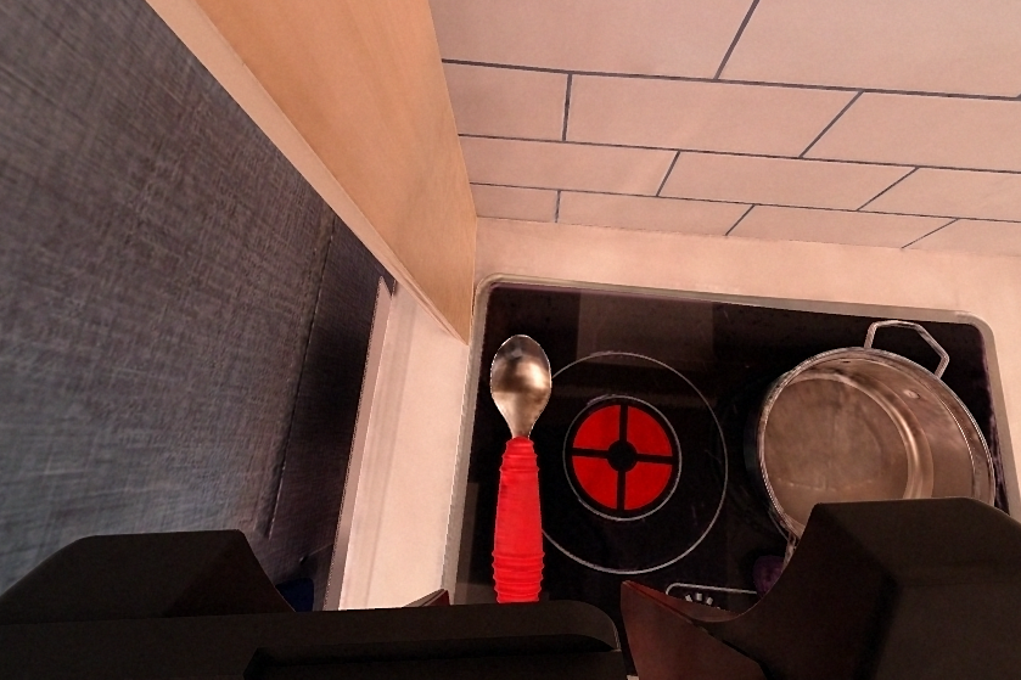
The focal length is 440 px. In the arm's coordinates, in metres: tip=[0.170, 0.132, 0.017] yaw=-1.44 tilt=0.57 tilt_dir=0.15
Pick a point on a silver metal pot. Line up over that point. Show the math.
Silver metal pot: pixel (843, 436)
Going straight down, the gripper lands at: (535, 550)
Error right in the picture ≈ 0.158 m
Error up in the picture ≈ 0.045 m
Picture right, in the arm's axes = (cos(yaw), sin(yaw)) = (cos(-1.44), sin(-1.44)) = (0.130, -0.991)
Picture up, in the arm's axes = (-sin(yaw), cos(yaw)) = (0.991, 0.130)
Move = error right × picture right + error up × picture up = 0.158 × (0.130, -0.991) + 0.045 × (0.991, 0.130) = (0.065, -0.151) m
Target = tip + move = (0.170, 0.132) + (0.065, -0.151) = (0.235, -0.019) m
Length of the move = √(0.065² + (-0.151)²) = 0.164 m
Lined up before moving (within 0.02 m)? 0.164 ≥ 0.02, so no
